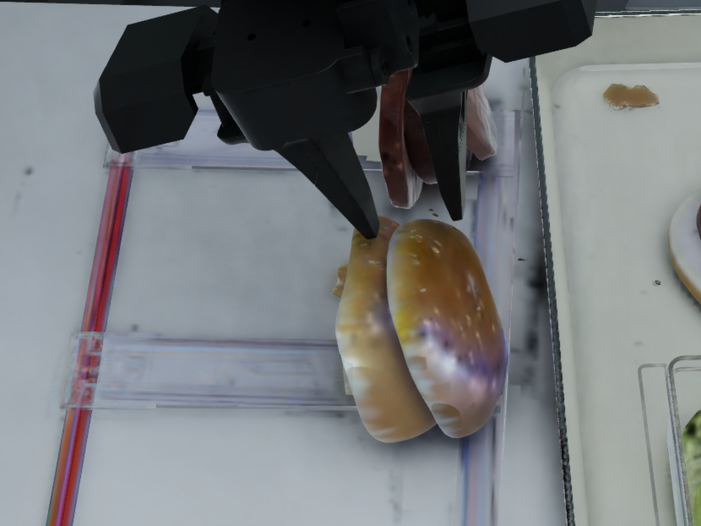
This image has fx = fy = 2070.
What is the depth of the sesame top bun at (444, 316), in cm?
82.2
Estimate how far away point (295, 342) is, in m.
0.885
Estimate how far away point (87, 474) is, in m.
0.850
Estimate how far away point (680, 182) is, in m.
0.935
